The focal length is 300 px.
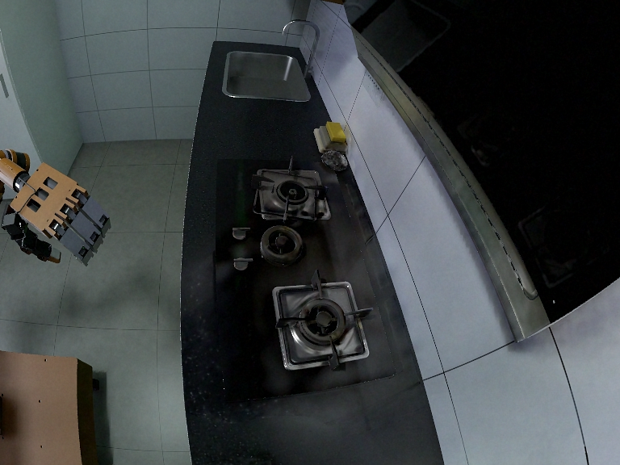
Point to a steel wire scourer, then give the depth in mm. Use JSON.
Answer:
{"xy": [333, 164], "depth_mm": 1013}

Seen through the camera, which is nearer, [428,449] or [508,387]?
[508,387]

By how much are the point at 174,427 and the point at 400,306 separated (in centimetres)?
112.9

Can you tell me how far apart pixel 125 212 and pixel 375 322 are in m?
1.663

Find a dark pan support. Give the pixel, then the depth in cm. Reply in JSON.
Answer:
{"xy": [365, 313], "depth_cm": 68.6}

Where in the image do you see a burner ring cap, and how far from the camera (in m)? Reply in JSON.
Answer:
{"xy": [315, 303], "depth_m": 0.675}

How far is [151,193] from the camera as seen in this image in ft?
5.900

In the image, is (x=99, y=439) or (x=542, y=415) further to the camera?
(x=99, y=439)

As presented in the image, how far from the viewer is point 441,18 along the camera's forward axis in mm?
275

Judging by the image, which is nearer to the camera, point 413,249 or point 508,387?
point 508,387

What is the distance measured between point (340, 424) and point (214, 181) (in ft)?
2.462

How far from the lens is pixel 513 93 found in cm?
21.4

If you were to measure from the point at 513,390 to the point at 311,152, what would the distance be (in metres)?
0.948

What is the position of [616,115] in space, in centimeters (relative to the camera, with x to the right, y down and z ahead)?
(18.7, -7.1, 10.7)

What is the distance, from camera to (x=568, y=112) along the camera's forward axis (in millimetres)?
152

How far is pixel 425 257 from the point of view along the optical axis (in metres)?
0.679

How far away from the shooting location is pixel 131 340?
1256 millimetres

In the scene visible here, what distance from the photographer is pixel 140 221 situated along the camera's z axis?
1.659 metres

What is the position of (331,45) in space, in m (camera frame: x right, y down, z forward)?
(0.098, -0.852, 1.202)

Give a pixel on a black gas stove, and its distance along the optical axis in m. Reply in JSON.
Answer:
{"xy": [325, 251], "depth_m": 0.818}

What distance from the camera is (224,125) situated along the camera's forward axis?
3.498 ft
